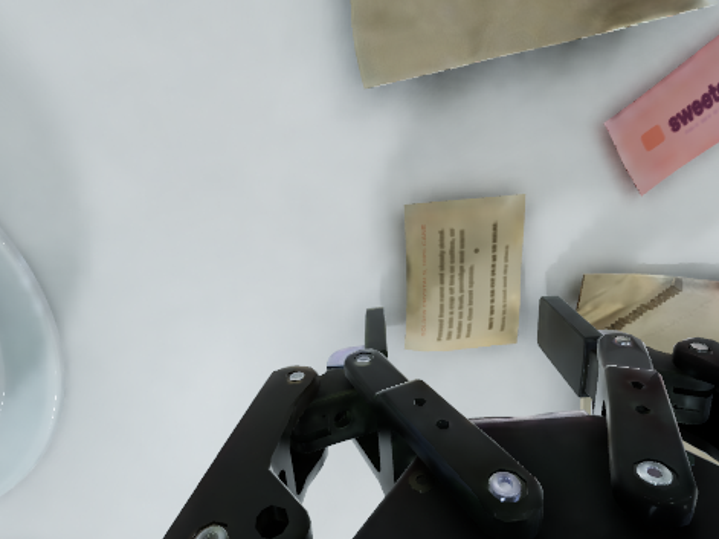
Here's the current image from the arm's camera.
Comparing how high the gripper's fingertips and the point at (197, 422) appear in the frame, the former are higher.
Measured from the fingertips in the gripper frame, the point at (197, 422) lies 0.11 m left, 0.05 m down and 0.01 m forward.
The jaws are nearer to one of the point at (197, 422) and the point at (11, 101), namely the point at (197, 422).
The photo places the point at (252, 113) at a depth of 0.15 m.
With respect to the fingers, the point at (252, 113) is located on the left.
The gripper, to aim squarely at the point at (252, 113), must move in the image up.
